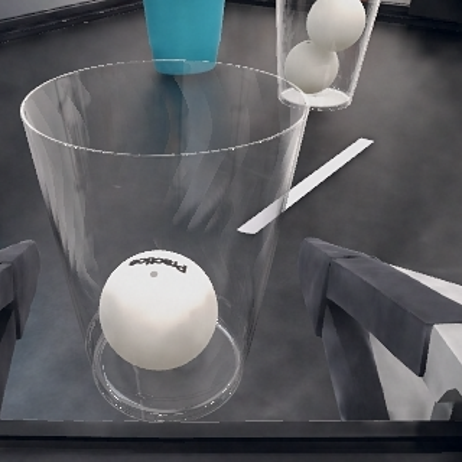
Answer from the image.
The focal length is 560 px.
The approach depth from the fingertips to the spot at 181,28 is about 13.1 inches.
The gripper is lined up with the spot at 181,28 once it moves 0.4 inches to the right and 0.1 inches up.
